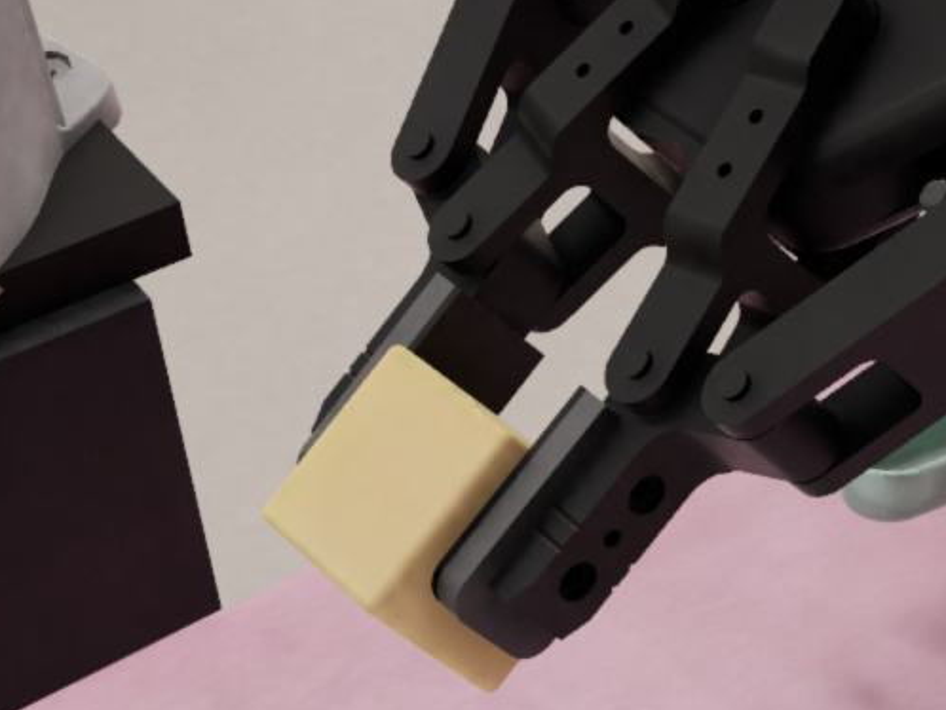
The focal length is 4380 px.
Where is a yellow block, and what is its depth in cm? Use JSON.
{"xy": [430, 469], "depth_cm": 63.4}
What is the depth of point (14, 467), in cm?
101.0
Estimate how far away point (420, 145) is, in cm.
66.8
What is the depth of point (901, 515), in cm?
85.1
